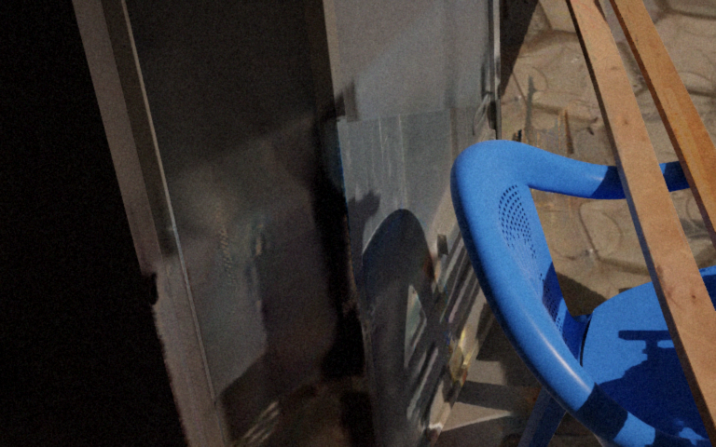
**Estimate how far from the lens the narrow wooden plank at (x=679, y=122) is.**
approx. 2.24 m

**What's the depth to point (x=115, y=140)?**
approx. 1.89 m

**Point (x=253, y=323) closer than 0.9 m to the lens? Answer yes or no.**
no

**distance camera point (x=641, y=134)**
approx. 2.22 m

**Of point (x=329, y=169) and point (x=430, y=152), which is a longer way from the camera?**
point (x=430, y=152)

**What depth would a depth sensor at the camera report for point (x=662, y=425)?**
approx. 2.07 m

